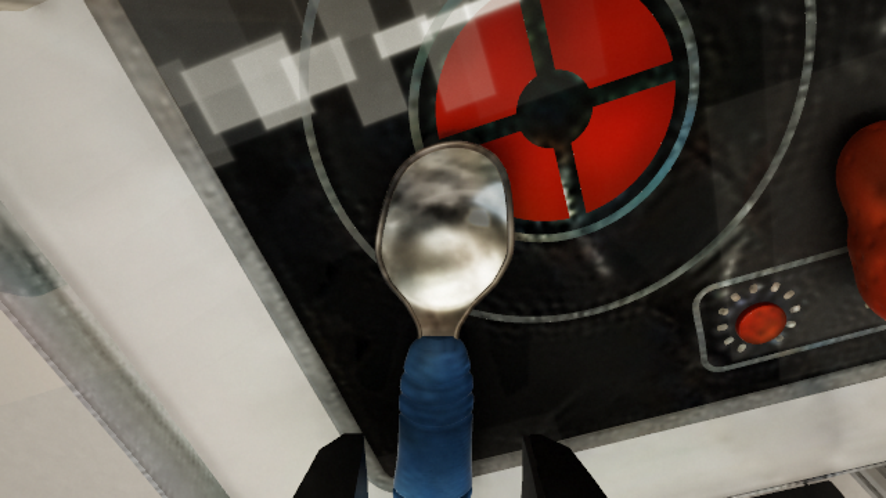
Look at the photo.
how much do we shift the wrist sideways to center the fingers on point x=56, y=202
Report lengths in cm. 9.4 cm to the left
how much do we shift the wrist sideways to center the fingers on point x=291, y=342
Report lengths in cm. 4.1 cm to the left
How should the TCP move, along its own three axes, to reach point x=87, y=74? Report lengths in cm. 7.7 cm to the left, then 8.9 cm up, then 2.1 cm forward
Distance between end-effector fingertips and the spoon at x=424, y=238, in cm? approx. 5.6 cm
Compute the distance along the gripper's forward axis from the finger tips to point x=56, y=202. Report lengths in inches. approx. 0.8 in
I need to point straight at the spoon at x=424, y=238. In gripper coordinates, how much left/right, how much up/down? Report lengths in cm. 0.5 cm to the left, then 5.3 cm up
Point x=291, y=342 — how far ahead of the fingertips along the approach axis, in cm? approx. 1.7 cm
